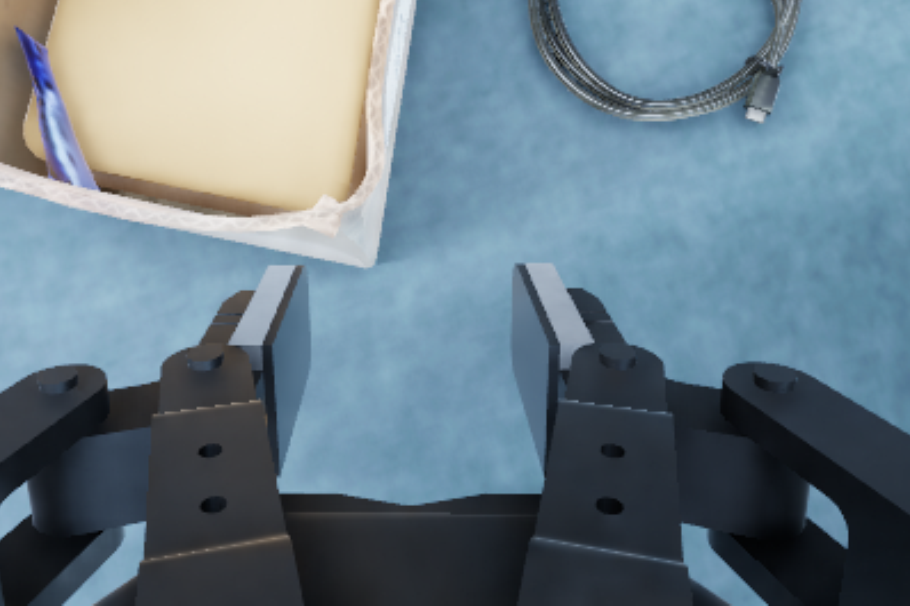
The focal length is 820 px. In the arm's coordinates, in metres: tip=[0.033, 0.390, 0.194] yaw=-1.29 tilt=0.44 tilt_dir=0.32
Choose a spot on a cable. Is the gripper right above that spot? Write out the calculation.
Cable: pixel (785, 1)
Spot straight below the gripper: (418, 329)
Offset right in the image ≈ 0.154 m
Offset up in the image ≈ 0.135 m
Image right, in the arm's axes = (cos(yaw), sin(yaw)) = (cos(-1.29), sin(-1.29)) = (0.277, -0.961)
Image up, in the arm's axes = (-sin(yaw), cos(yaw)) = (0.961, 0.277)
Move = offset right × image right + offset up × image up = 0.154 × (0.277, -0.961) + 0.135 × (0.961, 0.277) = (0.172, -0.111) m
Goal = tip + move = (0.033, 0.390) + (0.172, -0.111) = (0.205, 0.279) m
Length of the move = √(0.172² + (-0.111)²) = 0.205 m
Lined up (within 0.02 m)? 0.205 ≥ 0.02, so no
